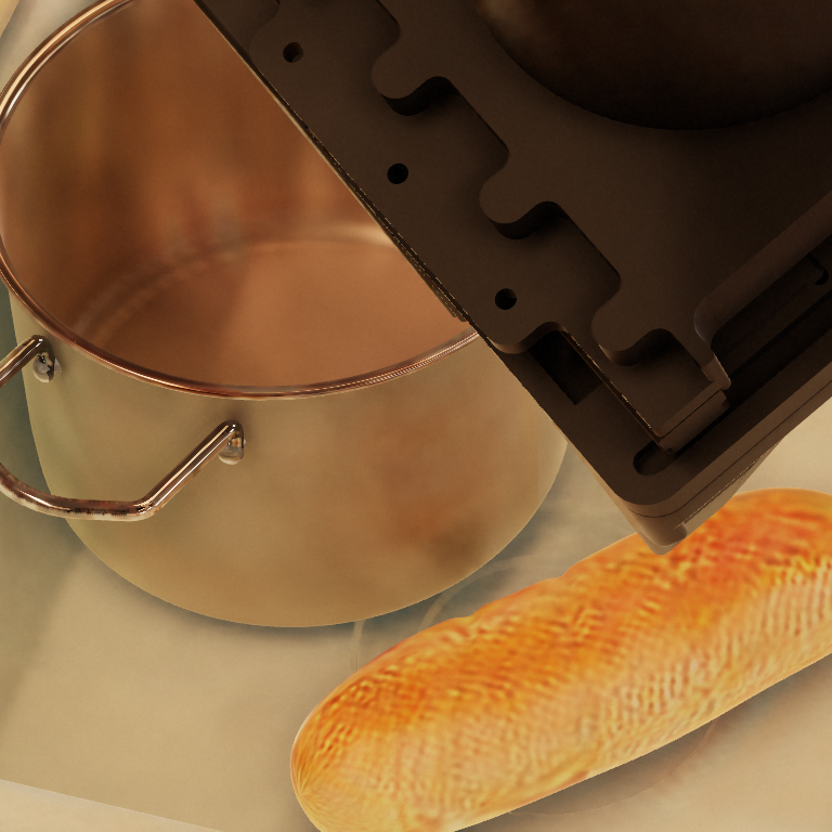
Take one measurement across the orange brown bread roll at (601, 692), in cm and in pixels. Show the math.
Real span ≈ 3.1 cm
Edge pixels: (549, 578), (633, 759)
Apparent span = √((633 - 549)² + (759 - 578)²) = 200 px
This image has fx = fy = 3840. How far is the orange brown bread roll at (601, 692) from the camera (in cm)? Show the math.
Distance = focal length × real span / apparent span = 3840 × 3.1 / 200 = 59.5 cm
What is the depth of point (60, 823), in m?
0.54
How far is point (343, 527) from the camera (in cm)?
60.4
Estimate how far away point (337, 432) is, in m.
0.59
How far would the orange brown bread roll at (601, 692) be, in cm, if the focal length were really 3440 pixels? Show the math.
Distance = focal length × real span / apparent span = 3440 × 3.1 / 200 = 53.3 cm
